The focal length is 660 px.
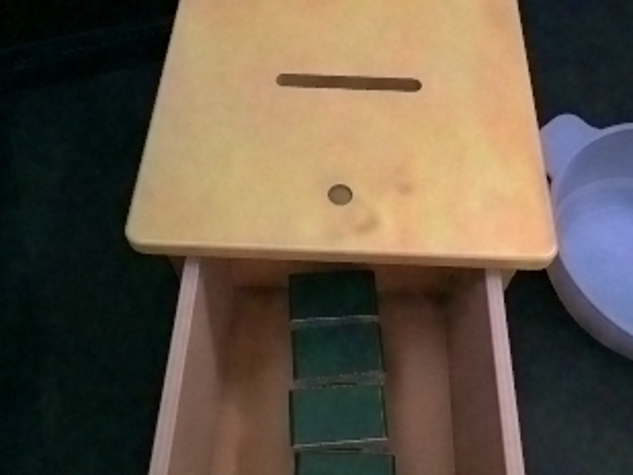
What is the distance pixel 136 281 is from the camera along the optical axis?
34.2 cm

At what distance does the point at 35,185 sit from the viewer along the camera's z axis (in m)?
0.37

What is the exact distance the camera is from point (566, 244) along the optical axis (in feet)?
1.14

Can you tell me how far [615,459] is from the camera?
0.995 ft

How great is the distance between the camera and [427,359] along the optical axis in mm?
309

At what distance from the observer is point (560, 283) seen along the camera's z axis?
0.30 metres

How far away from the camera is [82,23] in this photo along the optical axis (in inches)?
15.71

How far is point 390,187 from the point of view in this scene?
0.24 metres

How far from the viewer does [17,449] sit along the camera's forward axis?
309 millimetres
